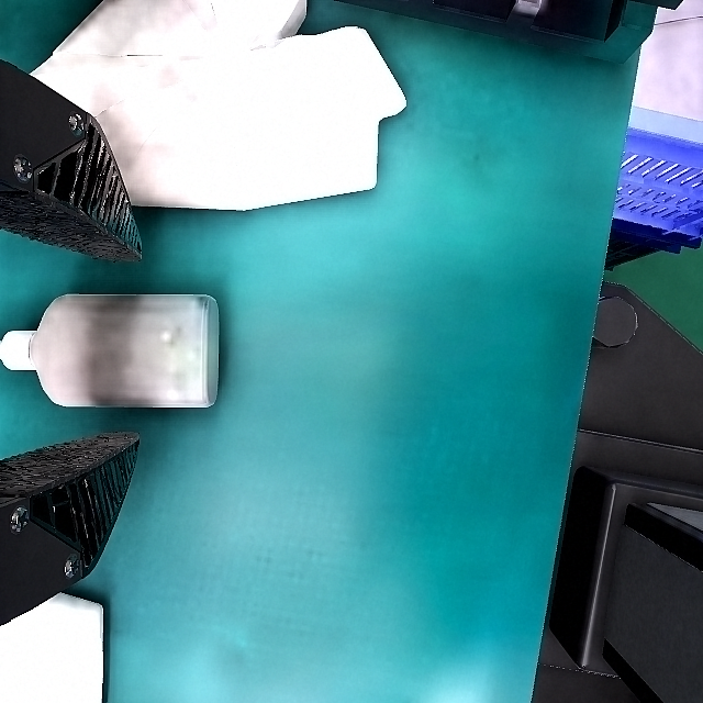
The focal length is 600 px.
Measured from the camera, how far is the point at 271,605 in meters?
0.203

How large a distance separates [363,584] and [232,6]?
19.0cm

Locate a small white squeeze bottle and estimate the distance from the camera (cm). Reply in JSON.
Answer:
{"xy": [144, 332], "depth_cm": 18.6}

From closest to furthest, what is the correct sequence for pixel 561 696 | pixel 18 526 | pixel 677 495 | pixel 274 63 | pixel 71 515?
pixel 18 526, pixel 71 515, pixel 274 63, pixel 677 495, pixel 561 696

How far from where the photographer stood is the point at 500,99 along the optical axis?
0.672 feet

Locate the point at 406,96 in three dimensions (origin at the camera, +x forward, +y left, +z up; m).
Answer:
(0.205, -0.019, 0.087)

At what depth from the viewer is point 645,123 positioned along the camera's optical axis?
0.446 metres

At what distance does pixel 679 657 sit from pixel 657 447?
247 mm

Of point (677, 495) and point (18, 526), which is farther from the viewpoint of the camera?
point (677, 495)

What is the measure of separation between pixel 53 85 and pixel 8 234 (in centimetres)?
5.3

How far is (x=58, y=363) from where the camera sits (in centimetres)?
18.5

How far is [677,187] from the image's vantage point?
1.867 feet

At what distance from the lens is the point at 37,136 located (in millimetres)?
126

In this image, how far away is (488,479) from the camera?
0.204 metres

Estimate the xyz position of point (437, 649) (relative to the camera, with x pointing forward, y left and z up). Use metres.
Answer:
(0.203, -0.029, -0.100)

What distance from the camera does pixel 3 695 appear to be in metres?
0.200

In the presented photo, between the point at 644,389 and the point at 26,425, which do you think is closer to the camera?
the point at 26,425

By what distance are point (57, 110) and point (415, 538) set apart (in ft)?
0.528
